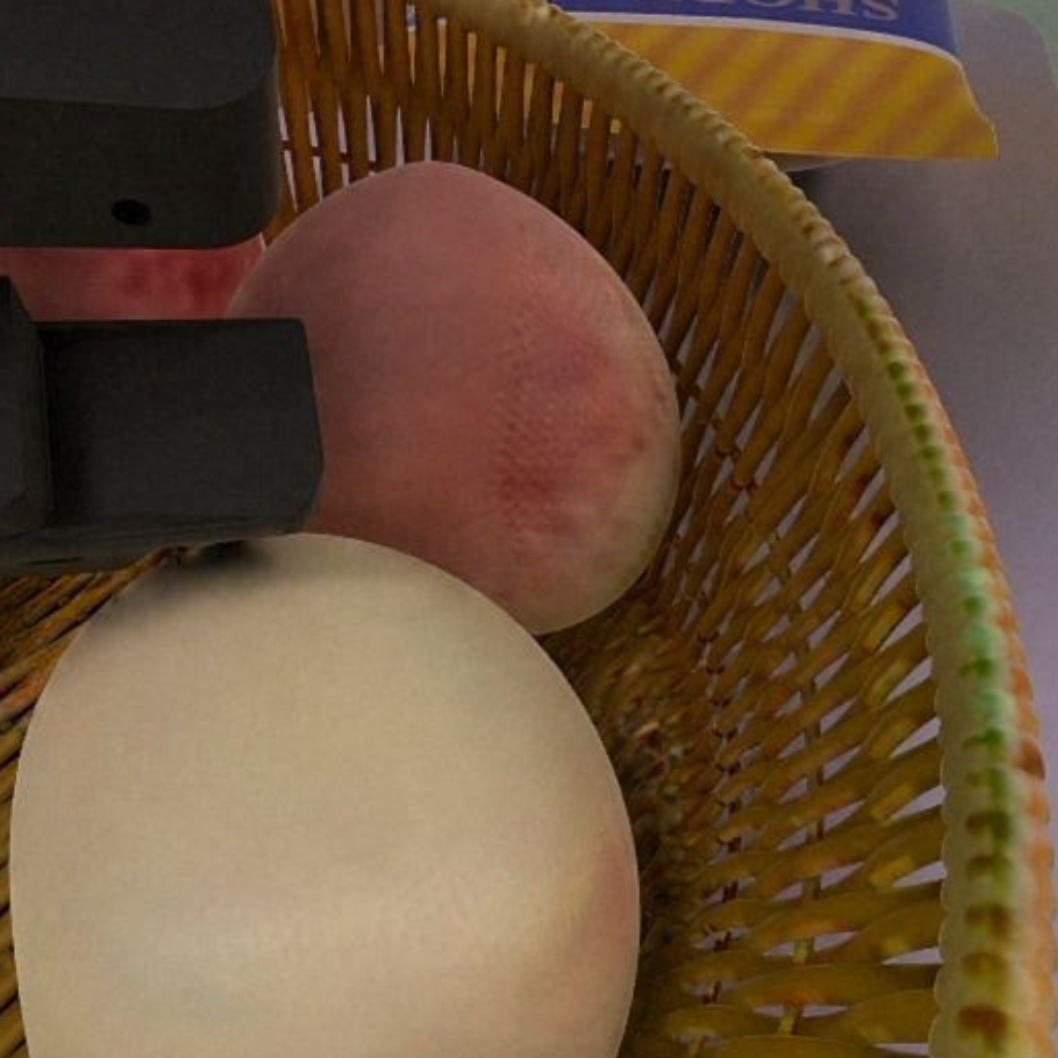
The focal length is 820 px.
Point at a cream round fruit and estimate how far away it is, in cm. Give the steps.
Position in the image: (376, 823)
Edge pixels: (10, 882), (638, 882)
Size in pixels = 638 - 10 = 628 px
Real size ≈ 5.7 cm
Distance from the camera = focal length * real size / size in pixels = 820 * 5.7 / 628 = 7.4 cm
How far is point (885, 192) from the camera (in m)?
0.257
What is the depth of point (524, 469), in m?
0.105
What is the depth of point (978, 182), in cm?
26.2
